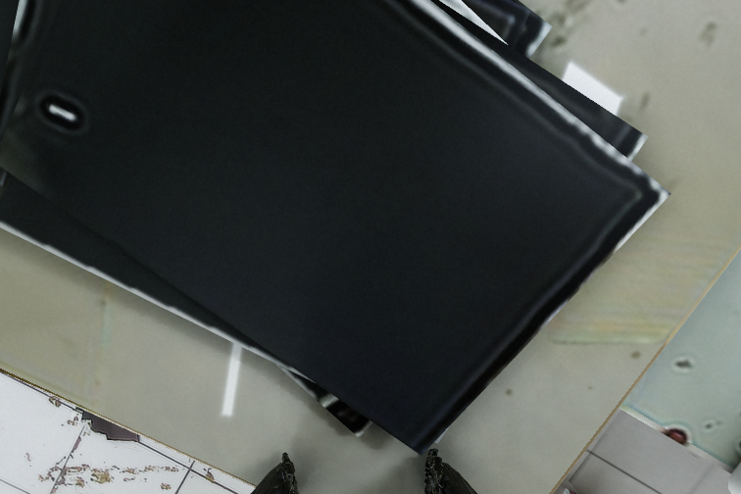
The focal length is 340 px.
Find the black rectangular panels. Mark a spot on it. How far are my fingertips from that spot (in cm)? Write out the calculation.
Where the fingertips would meet: at (363, 474), depth ≈ 9.5 cm
Black rectangular panels: at (222, 175), depth ≈ 7.1 cm
Ahead = object depth − fingertip depth = 7.1 − 9.5 = -2.4 cm
Right of the fingertips ≈ -3.0 cm
Down from the fingertips ≈ -7.6 cm
Total distance = √(ahead² + right² + down²) = √((-2.4)² + (-3.0)² + (-7.6)²) = 8.5 cm
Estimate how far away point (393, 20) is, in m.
0.065
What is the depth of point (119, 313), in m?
0.090
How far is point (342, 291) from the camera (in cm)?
7.4
